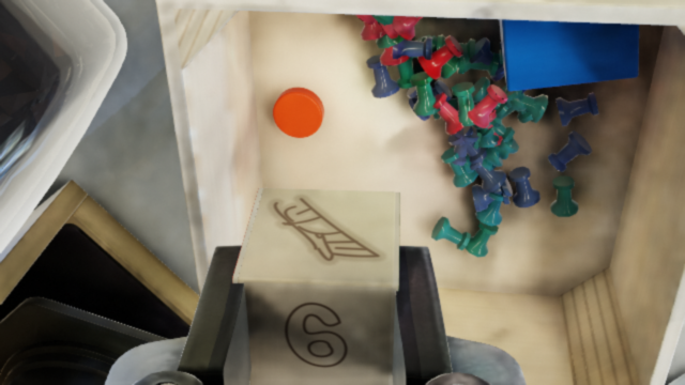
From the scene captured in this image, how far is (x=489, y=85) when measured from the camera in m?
0.22

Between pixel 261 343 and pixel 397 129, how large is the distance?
114mm

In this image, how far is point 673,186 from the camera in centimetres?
19.2

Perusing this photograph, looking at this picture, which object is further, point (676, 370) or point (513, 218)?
point (676, 370)

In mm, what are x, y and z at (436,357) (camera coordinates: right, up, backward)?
(15, -26, -117)

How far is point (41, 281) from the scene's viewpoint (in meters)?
0.28

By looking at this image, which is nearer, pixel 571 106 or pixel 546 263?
pixel 571 106

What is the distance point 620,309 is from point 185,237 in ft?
0.51

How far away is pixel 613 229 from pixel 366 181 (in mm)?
83

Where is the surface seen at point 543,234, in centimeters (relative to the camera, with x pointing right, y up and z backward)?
(6.8, -1.4, -25.2)

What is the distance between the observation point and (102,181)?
0.27 meters

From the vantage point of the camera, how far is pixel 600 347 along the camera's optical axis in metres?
0.23

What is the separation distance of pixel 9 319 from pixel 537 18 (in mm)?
202

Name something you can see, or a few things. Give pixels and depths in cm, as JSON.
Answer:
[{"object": "push pins", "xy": [441, 61], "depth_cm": 21.2}, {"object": "orange disc", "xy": [303, 109], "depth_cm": 23.4}]

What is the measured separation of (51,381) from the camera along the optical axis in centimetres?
24.9

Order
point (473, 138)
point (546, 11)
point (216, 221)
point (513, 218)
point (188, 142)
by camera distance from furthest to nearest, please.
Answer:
1. point (513, 218)
2. point (473, 138)
3. point (216, 221)
4. point (188, 142)
5. point (546, 11)

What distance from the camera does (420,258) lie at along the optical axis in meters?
0.14

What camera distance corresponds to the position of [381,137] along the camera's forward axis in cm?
24.1
